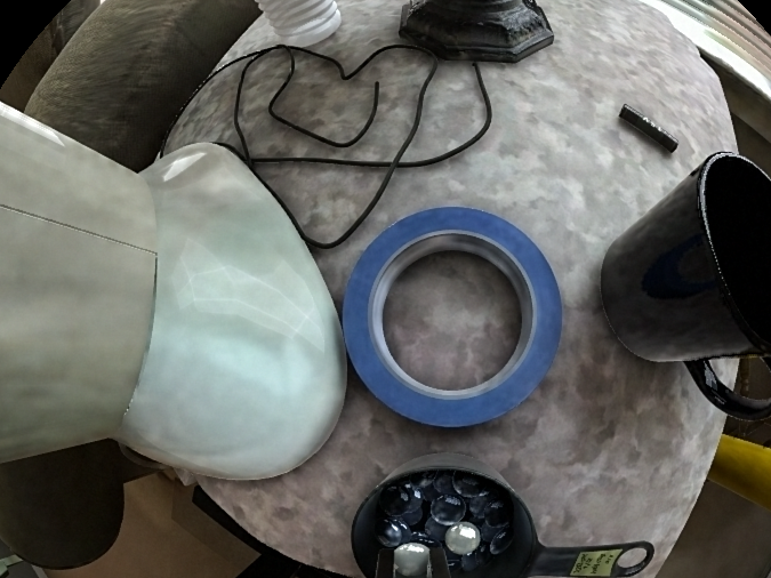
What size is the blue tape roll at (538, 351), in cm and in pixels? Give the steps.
Actual span ~ 10.5 cm
Opposite edges: (342, 316), (561, 316)
Apparent span = 561 - 342 = 219 px
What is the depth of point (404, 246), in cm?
15.5
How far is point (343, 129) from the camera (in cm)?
19.4
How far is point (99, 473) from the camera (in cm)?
25.7
